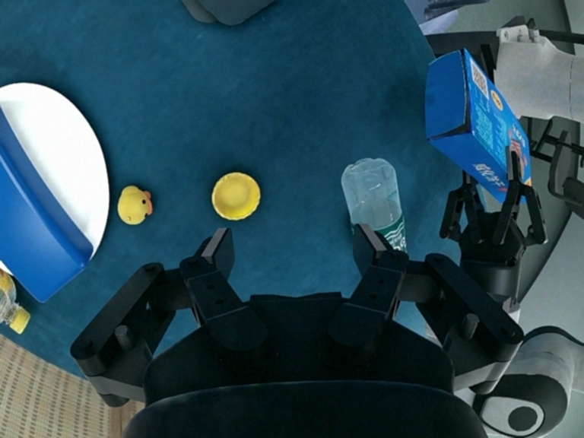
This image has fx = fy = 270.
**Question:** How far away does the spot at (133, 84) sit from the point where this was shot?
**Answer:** The camera is 19.4 centimetres from the spot at (133, 84).

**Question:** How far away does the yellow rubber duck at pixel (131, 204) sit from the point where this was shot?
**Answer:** The camera is 21.2 centimetres from the yellow rubber duck at pixel (131, 204).

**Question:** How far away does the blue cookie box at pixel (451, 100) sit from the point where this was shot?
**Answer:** The camera is 19.9 centimetres from the blue cookie box at pixel (451, 100).

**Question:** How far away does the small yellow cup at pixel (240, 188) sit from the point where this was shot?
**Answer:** The camera is 27.0 centimetres from the small yellow cup at pixel (240, 188).

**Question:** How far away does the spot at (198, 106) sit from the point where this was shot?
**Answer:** The camera is 22.6 centimetres from the spot at (198, 106).

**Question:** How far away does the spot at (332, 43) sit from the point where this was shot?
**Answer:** The camera is 24.4 centimetres from the spot at (332, 43).

